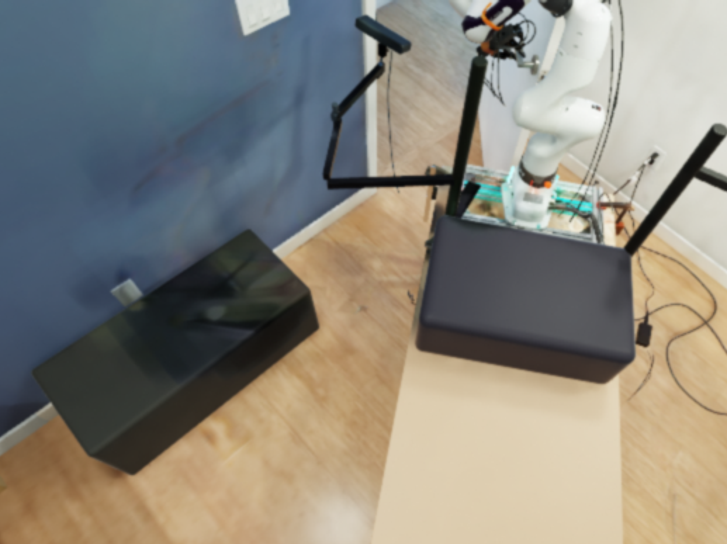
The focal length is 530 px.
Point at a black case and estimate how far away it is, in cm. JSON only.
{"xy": [220, 298], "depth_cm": 196.1}
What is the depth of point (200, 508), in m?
1.926
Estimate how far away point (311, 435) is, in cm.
208.4
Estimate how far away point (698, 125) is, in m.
2.205
